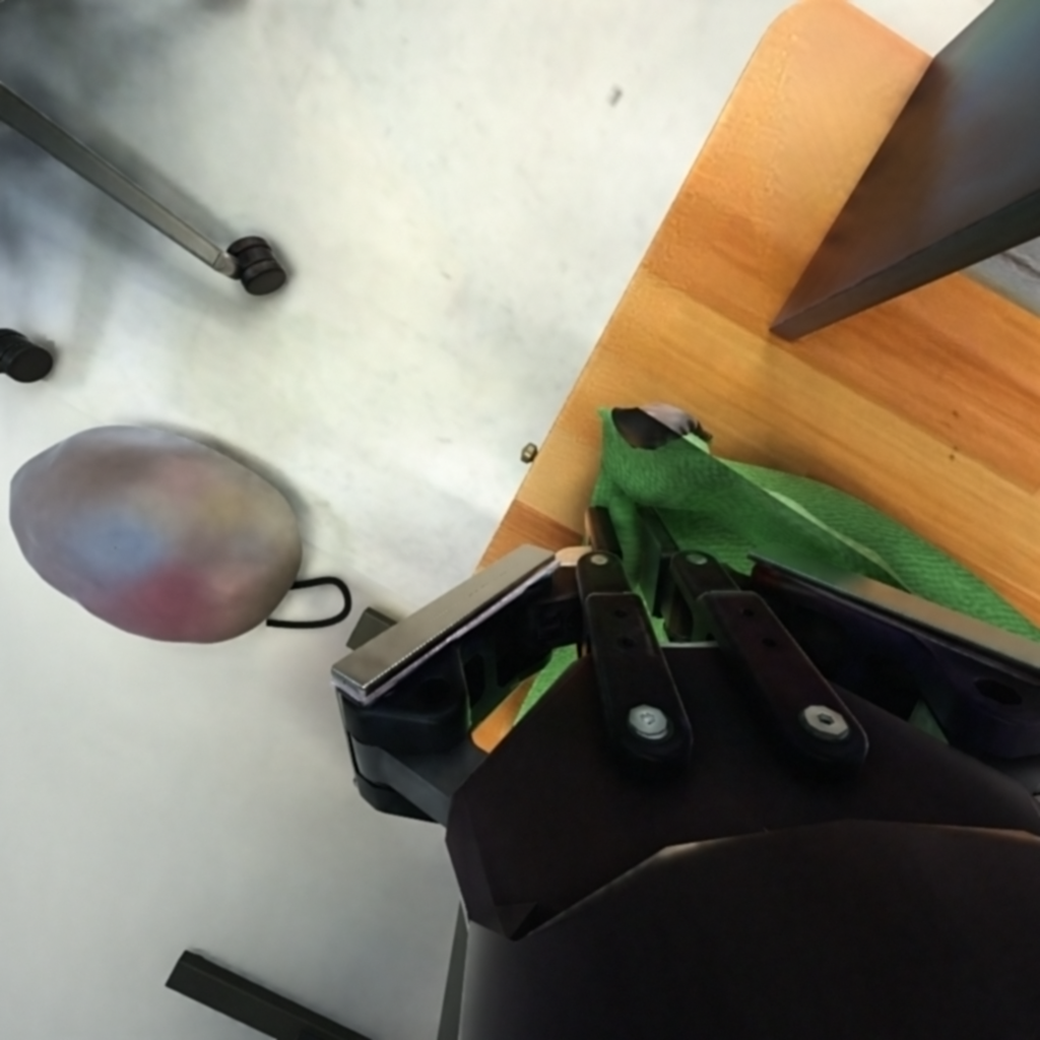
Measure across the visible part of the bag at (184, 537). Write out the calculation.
True span: about 28.1 cm
Endpoints: (133, 634), (227, 457)
Span in the image = sqrt((227 - 133)^2 + (634 - 457)^2) = 200 px
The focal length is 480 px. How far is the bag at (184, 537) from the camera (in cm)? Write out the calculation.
Depth = focal length * true span / span in the image = 480 * 28.1 / 200 = 67.4 cm
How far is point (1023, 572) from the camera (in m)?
0.178
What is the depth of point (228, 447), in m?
0.759
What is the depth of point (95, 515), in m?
0.626
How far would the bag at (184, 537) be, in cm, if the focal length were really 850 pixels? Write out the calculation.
Depth = focal length * true span / span in the image = 850 * 28.1 / 200 = 119.4 cm
